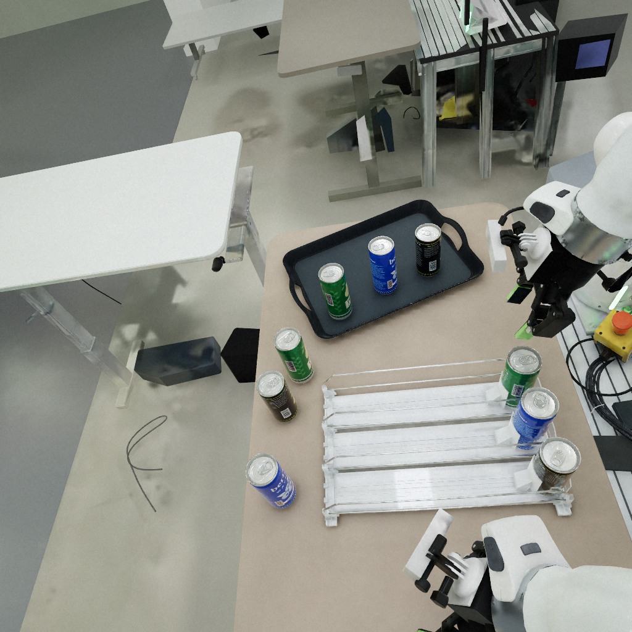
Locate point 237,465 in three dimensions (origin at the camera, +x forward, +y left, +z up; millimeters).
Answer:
(1859, 308, -588)

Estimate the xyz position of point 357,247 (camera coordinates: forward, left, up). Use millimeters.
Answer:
(1148, -100, 168)

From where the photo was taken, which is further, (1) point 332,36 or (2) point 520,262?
(1) point 332,36

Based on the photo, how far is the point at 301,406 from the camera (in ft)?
3.04

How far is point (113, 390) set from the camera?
221.0 centimetres

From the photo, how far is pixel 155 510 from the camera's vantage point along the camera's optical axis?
5.823 ft

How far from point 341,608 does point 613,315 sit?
31.11 inches

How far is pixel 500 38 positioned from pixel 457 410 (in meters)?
1.73

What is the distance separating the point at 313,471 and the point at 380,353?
0.882 feet

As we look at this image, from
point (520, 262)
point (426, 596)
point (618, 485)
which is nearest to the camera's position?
point (520, 262)

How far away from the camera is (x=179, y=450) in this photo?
1.95 metres

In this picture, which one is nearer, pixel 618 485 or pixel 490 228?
pixel 490 228

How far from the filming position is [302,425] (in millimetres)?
901

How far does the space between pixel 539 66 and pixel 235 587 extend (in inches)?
92.41

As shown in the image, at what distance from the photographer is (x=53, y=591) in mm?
1714

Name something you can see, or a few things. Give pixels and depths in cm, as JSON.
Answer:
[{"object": "blue water can", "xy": [532, 405], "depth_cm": 69.7}, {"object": "black drink can", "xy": [557, 453], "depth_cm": 66.6}, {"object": "green soda can", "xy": [518, 373], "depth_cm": 73.3}, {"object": "white can dispenser rack", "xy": [376, 478], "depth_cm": 80.5}]

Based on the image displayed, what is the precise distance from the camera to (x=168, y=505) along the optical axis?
1.82 m

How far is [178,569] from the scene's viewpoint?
1669mm
